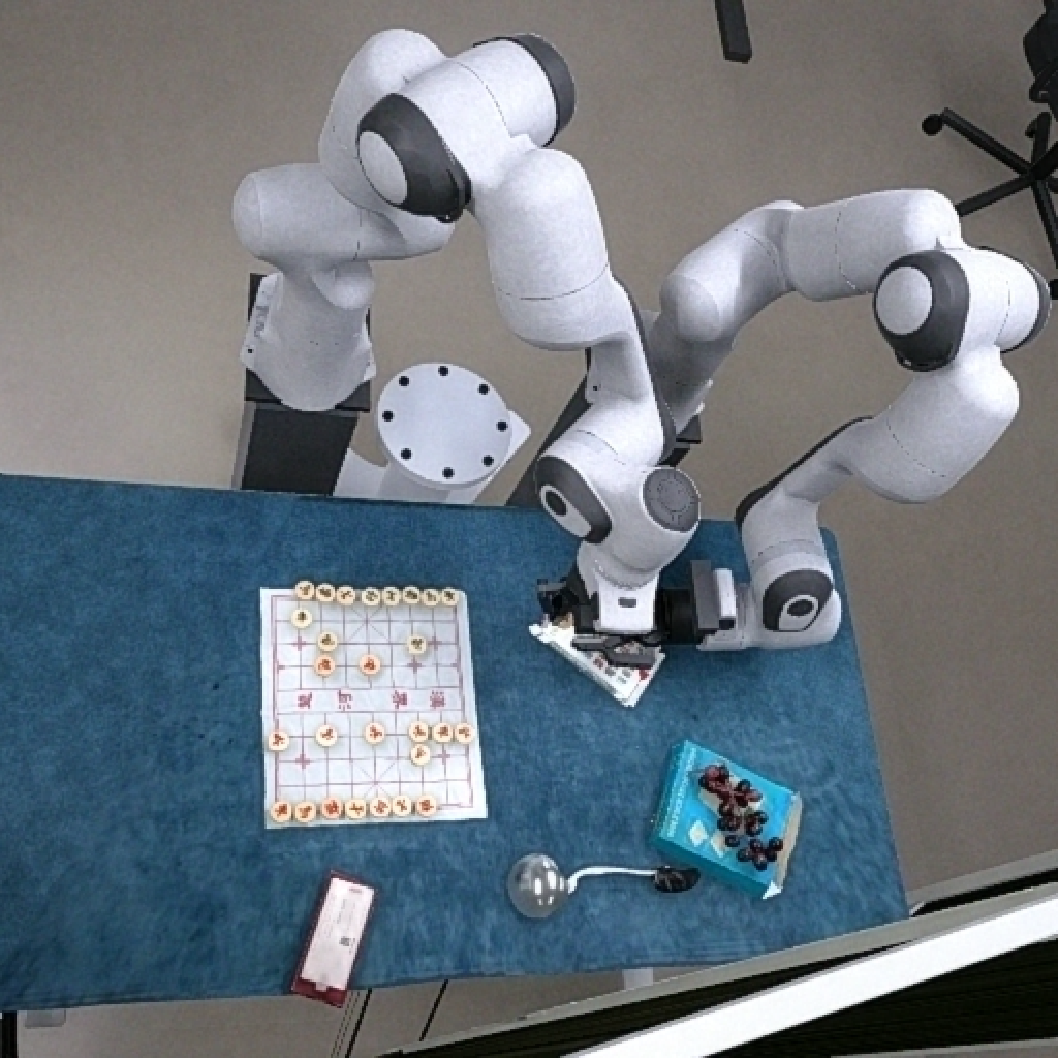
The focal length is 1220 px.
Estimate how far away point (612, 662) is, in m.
1.530
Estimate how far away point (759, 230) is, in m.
1.508
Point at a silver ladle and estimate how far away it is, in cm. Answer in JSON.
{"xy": [548, 891], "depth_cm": 144.3}
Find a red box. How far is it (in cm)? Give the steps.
Pixel: (339, 920)
Edge pixels: (316, 999), (356, 880)
Apparent span = sqrt((356 - 316)**2 + (999 - 880)**2) = 126 px
Physical span ~ 13.3 cm
Distance = focal length * physical span / apparent span = 1220 * 13.3 / 126 = 128.8 cm
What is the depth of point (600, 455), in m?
1.279
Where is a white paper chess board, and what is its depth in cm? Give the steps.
Pixel: (286, 703)
Edge pixels: (262, 708), (474, 703)
Apparent span = sqrt((474 - 262)**2 + (708 - 703)**2) = 212 px
Physical span ~ 26.5 cm
Distance = focal length * physical span / apparent span = 1220 * 26.5 / 212 = 152.5 cm
